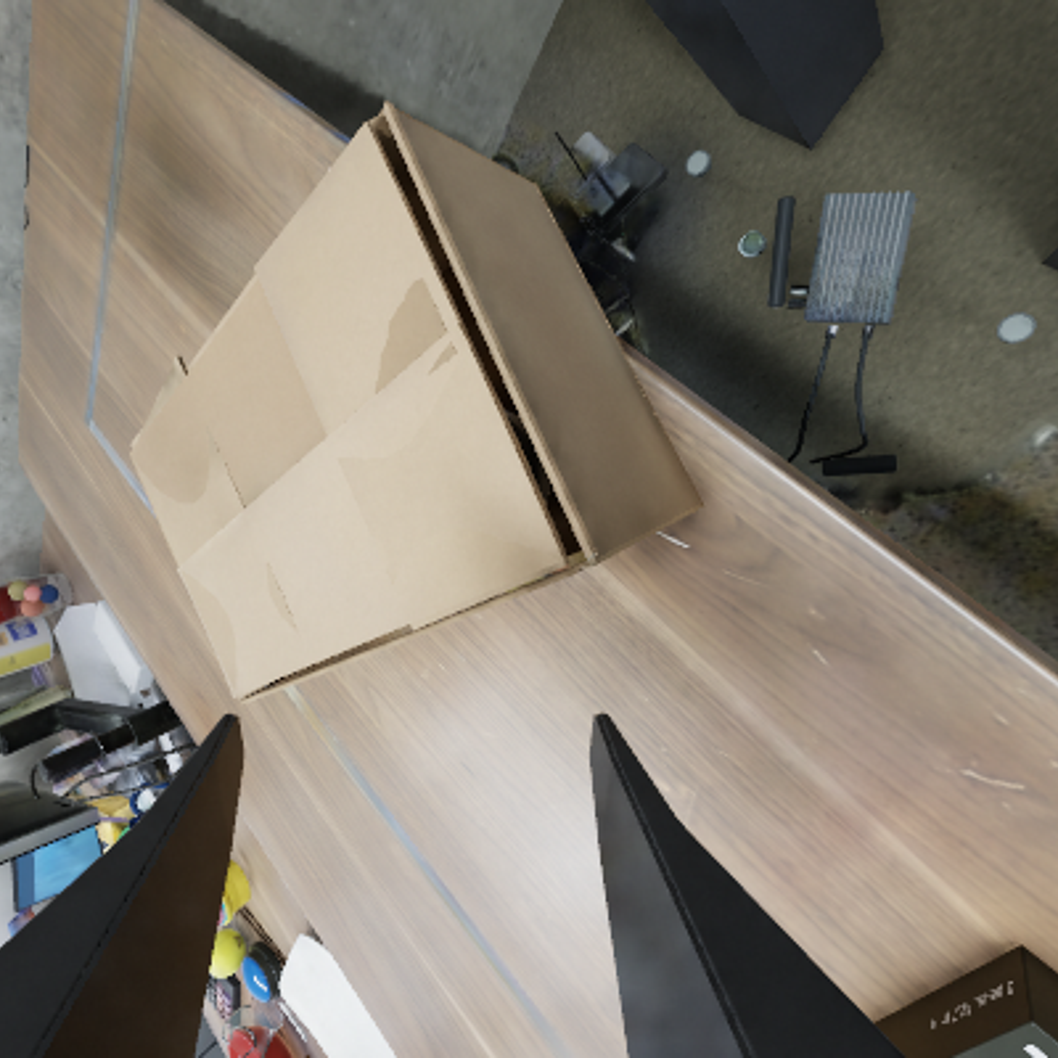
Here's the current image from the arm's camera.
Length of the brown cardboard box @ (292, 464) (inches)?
Around 12.8 inches
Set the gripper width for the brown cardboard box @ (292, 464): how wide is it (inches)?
Around 8.1 inches
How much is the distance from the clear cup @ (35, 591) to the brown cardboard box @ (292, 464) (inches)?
Around 40.5 inches
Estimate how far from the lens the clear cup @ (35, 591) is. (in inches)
Around 43.1 inches
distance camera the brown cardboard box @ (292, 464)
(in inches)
Around 12.9 inches
